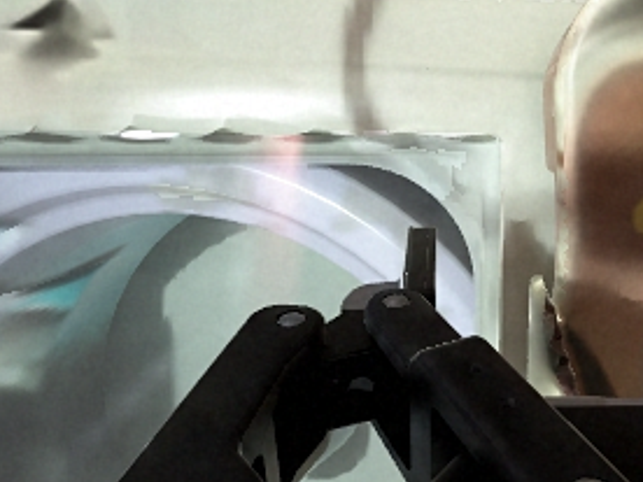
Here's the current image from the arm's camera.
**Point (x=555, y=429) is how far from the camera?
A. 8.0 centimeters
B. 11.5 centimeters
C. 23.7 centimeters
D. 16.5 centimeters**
A

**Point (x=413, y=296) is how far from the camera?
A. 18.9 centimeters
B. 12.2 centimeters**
B

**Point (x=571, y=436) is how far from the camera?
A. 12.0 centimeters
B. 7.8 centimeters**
B

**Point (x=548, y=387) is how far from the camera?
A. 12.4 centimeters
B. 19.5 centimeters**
B

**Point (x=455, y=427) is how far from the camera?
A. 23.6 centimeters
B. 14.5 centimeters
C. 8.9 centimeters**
C

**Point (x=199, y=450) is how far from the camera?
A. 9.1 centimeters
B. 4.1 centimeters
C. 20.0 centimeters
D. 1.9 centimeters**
A

